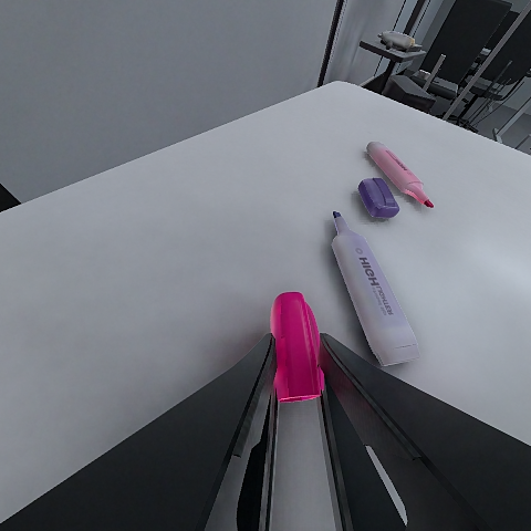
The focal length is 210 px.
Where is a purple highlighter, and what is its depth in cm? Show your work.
Position in the image: (347, 248)
Endpoints: (350, 297), (387, 279)
Size in the image = sqrt((387 - 350)^2 + (297 - 279)^2) = 41 px
True size ≈ 2.5 cm
Distance from the camera = focal length * true size / size in the image = 210 * 2.5 / 41 = 12.8 cm
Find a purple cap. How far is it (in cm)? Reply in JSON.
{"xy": [373, 197], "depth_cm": 17.2}
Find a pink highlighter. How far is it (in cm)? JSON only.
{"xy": [399, 168], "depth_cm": 21.1}
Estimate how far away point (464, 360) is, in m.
0.117
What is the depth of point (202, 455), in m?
0.025
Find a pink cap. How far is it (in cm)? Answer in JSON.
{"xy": [302, 325], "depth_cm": 7.4}
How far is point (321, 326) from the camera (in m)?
0.113
